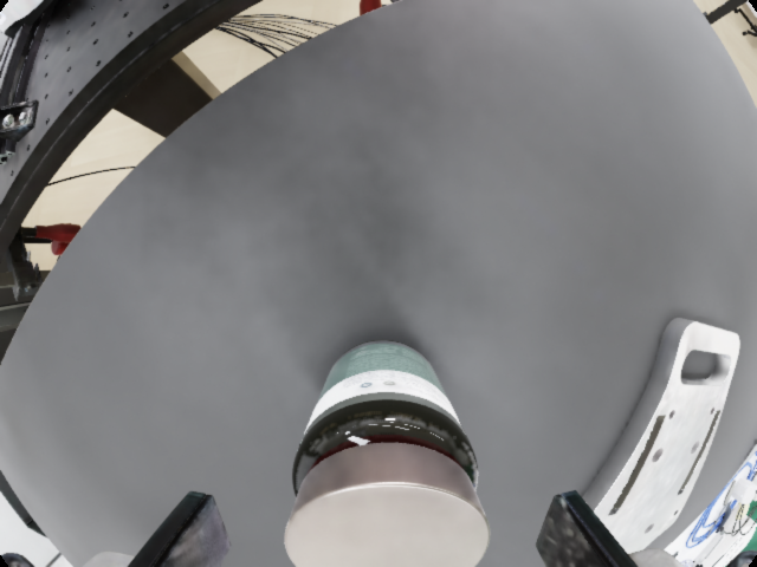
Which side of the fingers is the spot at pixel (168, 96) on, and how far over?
left 21.9 centimetres
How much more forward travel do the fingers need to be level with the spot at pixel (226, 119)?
10.3 centimetres
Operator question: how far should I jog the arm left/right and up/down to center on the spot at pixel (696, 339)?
right 24.3 centimetres and up 1.4 centimetres
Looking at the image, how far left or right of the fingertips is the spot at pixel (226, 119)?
left 9.5 centimetres
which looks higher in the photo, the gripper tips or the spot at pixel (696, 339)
the spot at pixel (696, 339)
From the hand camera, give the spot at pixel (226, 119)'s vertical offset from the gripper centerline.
up 15.7 centimetres
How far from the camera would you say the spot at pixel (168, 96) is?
24.4 centimetres
